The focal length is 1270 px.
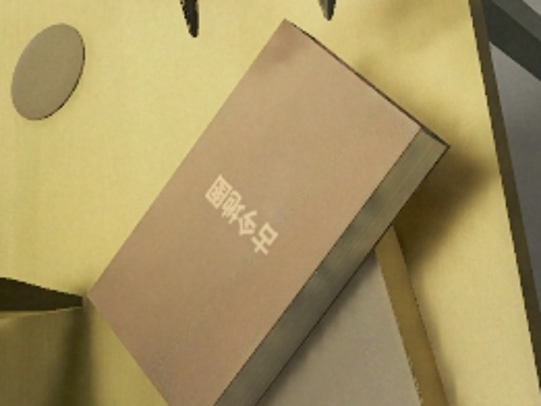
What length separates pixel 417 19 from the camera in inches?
38.55

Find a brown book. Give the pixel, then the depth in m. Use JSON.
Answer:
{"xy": [237, 320], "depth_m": 0.897}

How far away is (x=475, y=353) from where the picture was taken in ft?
2.848

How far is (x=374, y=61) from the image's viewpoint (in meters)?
0.994

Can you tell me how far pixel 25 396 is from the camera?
44.41 inches

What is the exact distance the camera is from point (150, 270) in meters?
0.964

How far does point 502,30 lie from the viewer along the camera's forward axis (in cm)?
130.2

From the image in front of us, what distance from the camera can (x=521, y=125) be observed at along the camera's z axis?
178.1 cm

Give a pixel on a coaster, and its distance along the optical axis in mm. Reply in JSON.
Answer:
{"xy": [52, 67], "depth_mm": 1237}

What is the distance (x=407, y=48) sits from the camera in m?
0.977
